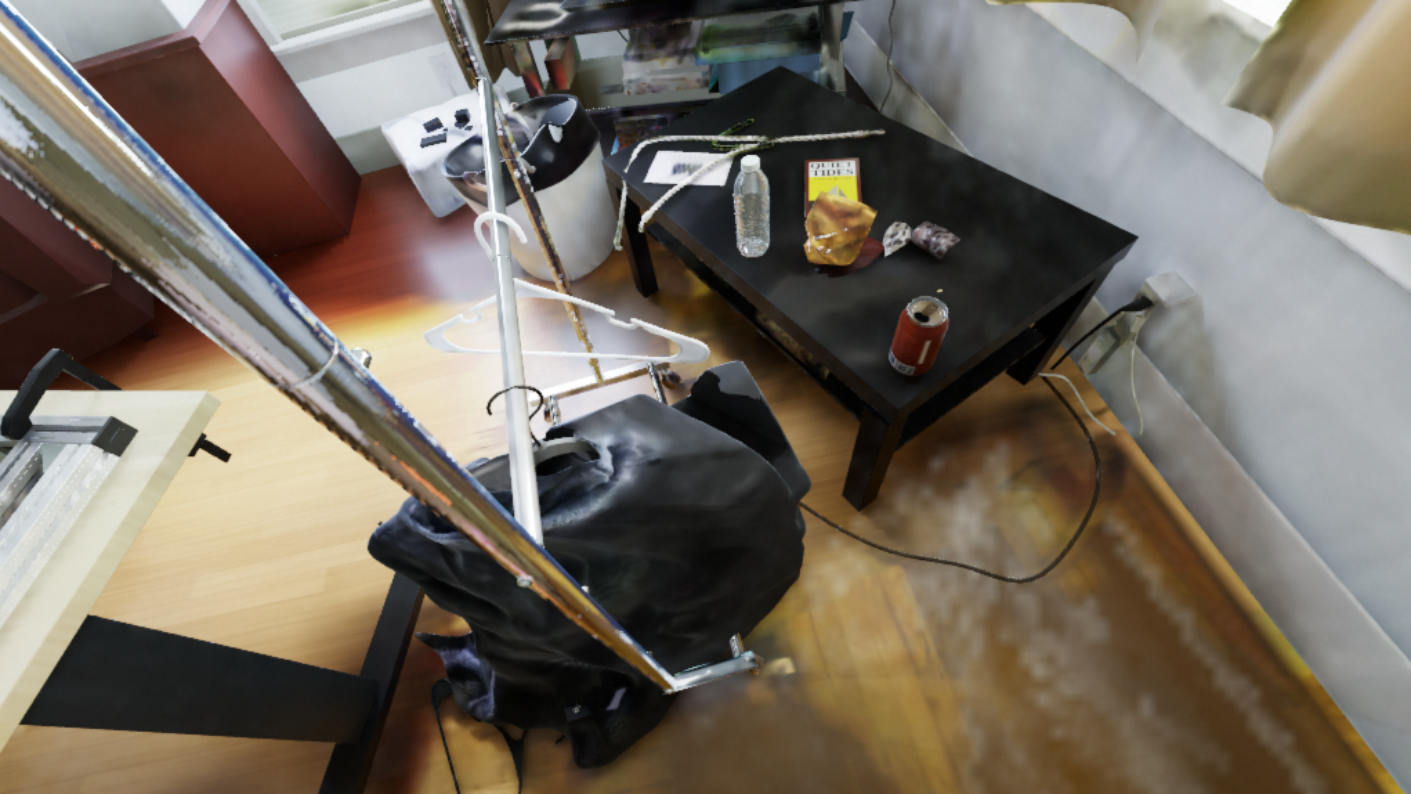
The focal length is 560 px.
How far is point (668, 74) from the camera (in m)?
1.76
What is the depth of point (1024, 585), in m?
1.06
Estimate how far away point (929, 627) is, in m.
1.05
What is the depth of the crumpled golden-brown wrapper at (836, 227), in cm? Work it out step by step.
True span ~ 12.1 cm
Edges: (821, 264), (848, 199)
Span in the image = sqrt((848 - 821)**2 + (264 - 199)**2) = 70 px
Depth = focal length * true span / span in the image = 560 * 12.1 / 70 = 96.8 cm
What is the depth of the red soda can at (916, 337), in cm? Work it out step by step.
True span ~ 12.8 cm
Edges: (902, 374), (933, 297)
Span in the image = sqrt((933 - 902)**2 + (374 - 297)**2) = 83 px
Depth = focal length * true span / span in the image = 560 * 12.8 / 83 = 86.4 cm
